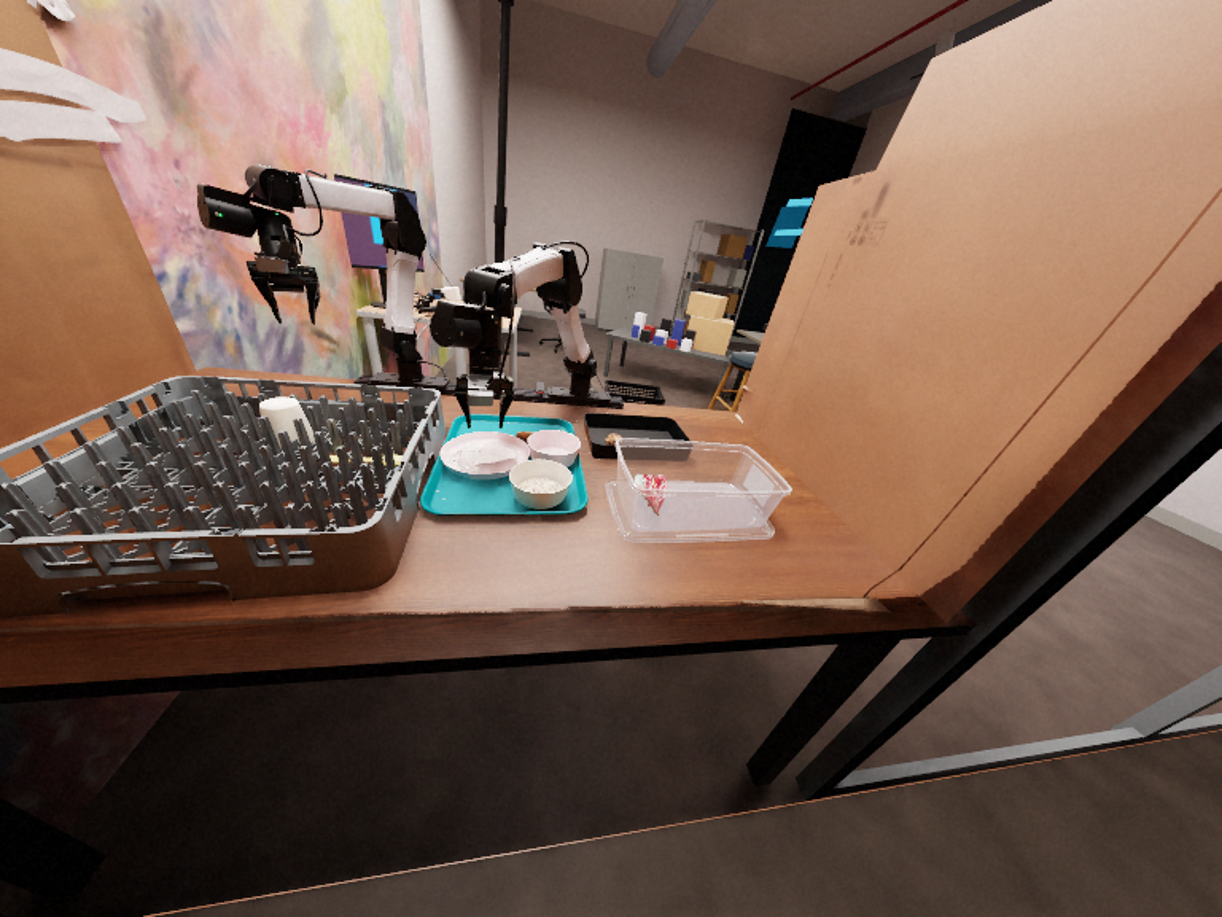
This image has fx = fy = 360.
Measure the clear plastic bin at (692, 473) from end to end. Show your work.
Real span: about 33.1 cm
Edges: (617, 484), (788, 484)
Span in pixels = 788 - 617 = 171 px
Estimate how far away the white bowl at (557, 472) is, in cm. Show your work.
Real span: about 11.4 cm
Edges: (511, 484), (569, 484)
Span in pixels = 569 - 511 = 58 px
Distance from the camera = focal length * real span / span in pixels = 360 * 11.4 / 58 = 70.8 cm
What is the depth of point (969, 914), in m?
0.827
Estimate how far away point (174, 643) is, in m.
0.398
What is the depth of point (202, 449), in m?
0.648
